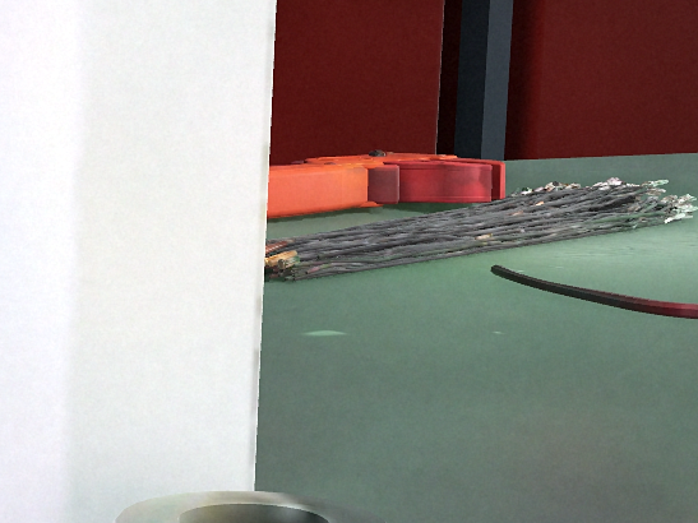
How far back from the lens is the spot at pixel column 278, row 149? I need it in feet. Leave out the unit. -> 7.7
Okay, how far behind the spot at pixel column 582, row 231 does the spot at pixel column 445, row 45 sit? I need it in feet. Leave out the unit. -> 6.0
Can you tell if the spot at pixel column 696, row 107 is more than 4 feet away from the camera? -> Yes
How far does the camera sit from the spot at pixel column 674, row 4? I need it in feet. Leave out the unit. -> 9.2
What's the range from the camera to the spot at pixel column 573, row 24? I need it in feet. Leave out the unit. -> 8.8
i need the depth for the spot at pixel column 556, row 77
I need it in feet. Leave out the unit. -> 8.7
what's the real distance the spot at pixel column 674, row 4 to the spot at pixel column 278, row 149
I need it in feet. Leave out the unit. -> 2.3
